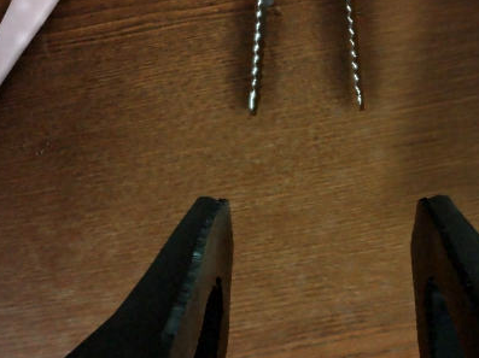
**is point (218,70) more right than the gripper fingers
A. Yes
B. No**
B. No

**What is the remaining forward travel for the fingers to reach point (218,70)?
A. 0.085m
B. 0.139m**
B. 0.139m

